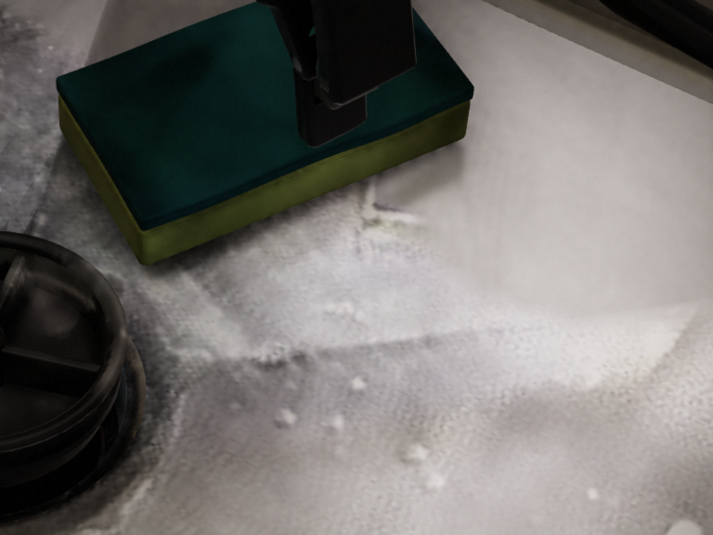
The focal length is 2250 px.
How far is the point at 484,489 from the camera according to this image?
0.697 meters

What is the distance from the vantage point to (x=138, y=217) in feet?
2.373

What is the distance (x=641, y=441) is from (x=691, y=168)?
0.395 feet

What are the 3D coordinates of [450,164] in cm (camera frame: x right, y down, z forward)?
(3.3, -3.6, 78.4)

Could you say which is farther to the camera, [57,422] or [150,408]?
[150,408]

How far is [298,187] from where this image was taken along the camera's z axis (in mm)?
753

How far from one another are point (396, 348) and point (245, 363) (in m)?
0.050

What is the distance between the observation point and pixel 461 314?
0.743m

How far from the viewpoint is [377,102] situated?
76.1 cm

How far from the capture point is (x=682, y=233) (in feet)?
2.520

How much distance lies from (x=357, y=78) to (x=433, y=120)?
0.395 feet

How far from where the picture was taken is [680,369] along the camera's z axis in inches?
28.76

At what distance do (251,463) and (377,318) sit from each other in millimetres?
72

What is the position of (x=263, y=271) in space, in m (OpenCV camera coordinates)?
(-0.031, 0.001, 0.751)

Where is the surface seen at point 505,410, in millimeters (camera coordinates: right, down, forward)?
(47, 45, 718)

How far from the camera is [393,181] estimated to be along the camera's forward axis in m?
0.778

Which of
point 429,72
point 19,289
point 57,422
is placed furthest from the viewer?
point 429,72

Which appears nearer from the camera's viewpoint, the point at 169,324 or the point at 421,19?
the point at 169,324

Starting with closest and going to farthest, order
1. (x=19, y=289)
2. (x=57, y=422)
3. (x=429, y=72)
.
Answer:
(x=57, y=422) < (x=19, y=289) < (x=429, y=72)

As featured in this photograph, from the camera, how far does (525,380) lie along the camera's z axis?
72.6 cm

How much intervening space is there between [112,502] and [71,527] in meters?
0.015
